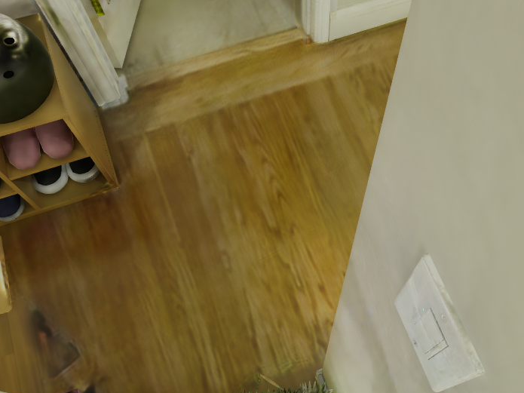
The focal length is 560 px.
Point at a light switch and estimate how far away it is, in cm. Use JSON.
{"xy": [464, 362], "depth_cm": 34.9}
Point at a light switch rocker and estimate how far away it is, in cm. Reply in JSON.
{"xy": [429, 325], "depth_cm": 39.0}
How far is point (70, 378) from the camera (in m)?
1.615
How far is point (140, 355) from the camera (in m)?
1.650
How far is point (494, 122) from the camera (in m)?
0.229
